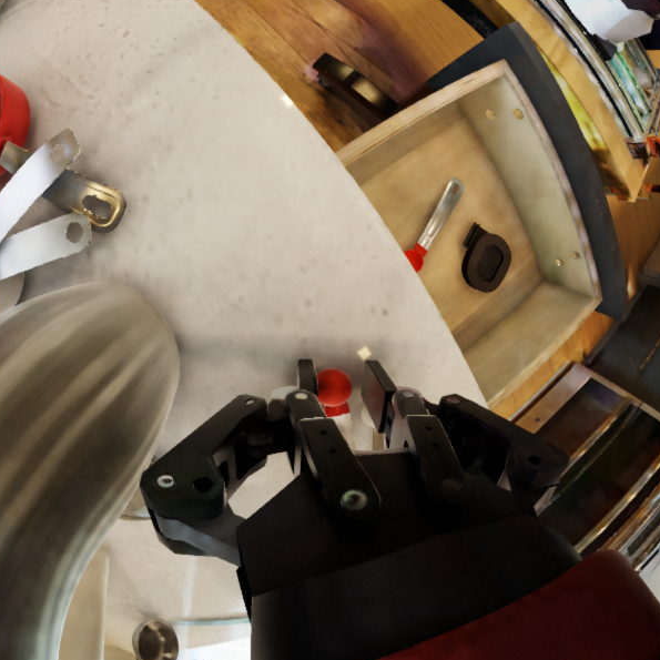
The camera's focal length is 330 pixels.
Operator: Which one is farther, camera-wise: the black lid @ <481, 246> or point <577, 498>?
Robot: Comparing how far the black lid @ <481, 246> and point <577, 498> are from the camera, the farther is point <577, 498>.
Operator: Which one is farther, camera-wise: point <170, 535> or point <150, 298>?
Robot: Comparing how far point <170, 535> and point <150, 298> are from the camera, the farther is point <150, 298>.
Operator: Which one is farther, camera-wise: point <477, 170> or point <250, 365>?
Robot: Comparing how far point <477, 170> and point <250, 365> are from the camera, the farther is point <477, 170>.
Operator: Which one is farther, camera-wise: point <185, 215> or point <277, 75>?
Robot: Comparing how far point <185, 215> and point <277, 75> are from the camera, the farther is point <277, 75>.
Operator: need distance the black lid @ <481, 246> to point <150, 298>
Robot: As the crow flies, the black lid @ <481, 246> to point <150, 298> is 307 mm.
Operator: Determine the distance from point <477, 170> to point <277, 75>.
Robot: Measured point to point, point <477, 170> and point <277, 75> are 902 mm apart.
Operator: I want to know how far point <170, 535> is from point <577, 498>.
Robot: Point <170, 535> and point <577, 498> sit about 1429 mm from each other.
